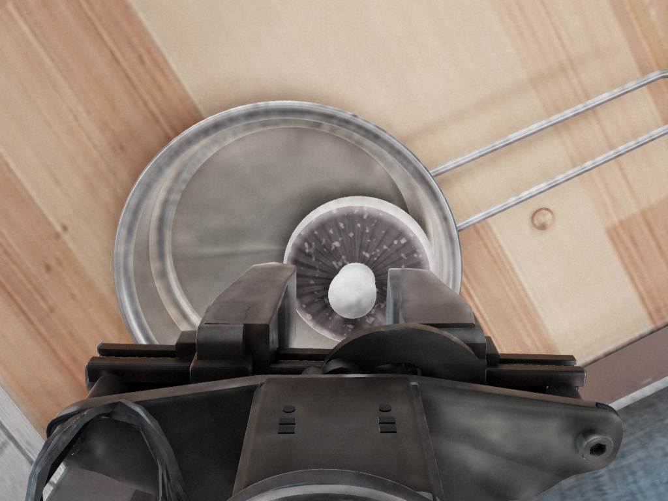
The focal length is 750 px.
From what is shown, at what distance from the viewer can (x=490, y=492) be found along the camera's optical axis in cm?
13.6

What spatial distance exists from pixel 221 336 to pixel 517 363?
0.06 metres

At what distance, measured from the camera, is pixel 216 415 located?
0.13m

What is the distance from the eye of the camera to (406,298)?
163 mm

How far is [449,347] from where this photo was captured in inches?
5.45

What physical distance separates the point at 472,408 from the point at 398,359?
0.64 inches

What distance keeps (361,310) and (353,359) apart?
0.212ft

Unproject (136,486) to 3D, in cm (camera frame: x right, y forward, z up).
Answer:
(-3.5, 13.5, -4.3)

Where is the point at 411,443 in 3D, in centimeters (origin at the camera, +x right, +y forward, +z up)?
(1.1, 11.0, -2.8)

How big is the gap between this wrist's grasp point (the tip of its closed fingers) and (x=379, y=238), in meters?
0.03

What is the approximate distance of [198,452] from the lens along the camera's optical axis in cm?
13.4

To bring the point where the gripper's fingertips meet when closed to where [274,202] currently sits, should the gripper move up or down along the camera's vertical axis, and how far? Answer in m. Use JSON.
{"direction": "up", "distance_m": 0.029}

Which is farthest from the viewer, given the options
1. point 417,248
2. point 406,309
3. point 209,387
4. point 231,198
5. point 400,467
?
point 231,198

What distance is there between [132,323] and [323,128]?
0.267 feet

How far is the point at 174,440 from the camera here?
13.3cm

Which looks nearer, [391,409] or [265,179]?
[391,409]

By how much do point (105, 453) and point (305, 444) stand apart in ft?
0.14

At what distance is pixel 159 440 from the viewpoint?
10.4cm

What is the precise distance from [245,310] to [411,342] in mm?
36

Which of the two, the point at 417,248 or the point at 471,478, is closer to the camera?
the point at 471,478

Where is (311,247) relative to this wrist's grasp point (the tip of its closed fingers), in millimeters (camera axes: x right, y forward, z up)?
(-8, 25, 15)

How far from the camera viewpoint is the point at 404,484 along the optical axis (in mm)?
100

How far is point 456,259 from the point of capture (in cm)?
21.3

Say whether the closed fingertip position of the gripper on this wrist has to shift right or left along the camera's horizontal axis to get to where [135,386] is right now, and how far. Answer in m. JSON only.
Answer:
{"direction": "left", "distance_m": 0.042}

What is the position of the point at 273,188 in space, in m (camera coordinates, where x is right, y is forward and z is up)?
(-0.019, 0.236, 0.019)

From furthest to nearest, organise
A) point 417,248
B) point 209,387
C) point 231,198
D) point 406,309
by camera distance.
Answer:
point 231,198, point 417,248, point 406,309, point 209,387
